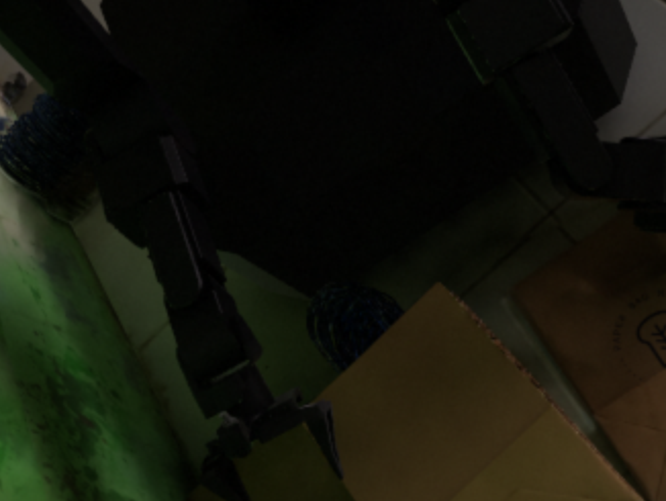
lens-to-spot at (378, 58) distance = 114.1 cm
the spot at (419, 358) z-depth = 106.8 cm
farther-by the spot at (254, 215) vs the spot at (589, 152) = 20.9 cm
